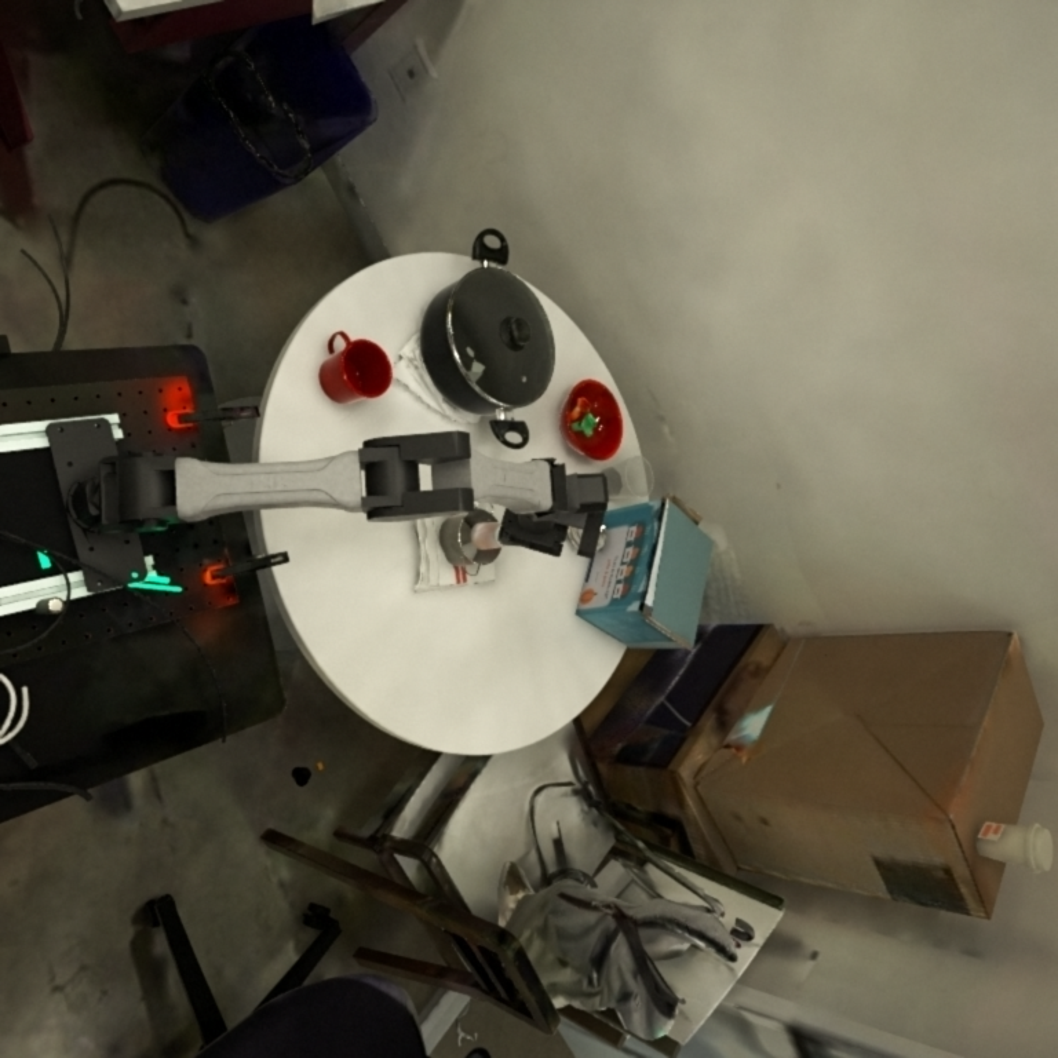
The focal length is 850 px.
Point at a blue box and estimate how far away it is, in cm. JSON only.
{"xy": [644, 576], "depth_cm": 159.7}
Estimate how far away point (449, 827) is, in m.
1.595
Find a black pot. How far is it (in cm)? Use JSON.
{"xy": [449, 376], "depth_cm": 142.5}
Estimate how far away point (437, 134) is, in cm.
201.9
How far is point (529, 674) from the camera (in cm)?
158.6
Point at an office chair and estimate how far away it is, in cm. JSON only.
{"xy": [375, 1000], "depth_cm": 159.3}
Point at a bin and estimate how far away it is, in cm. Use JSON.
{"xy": [223, 119], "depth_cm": 170.8}
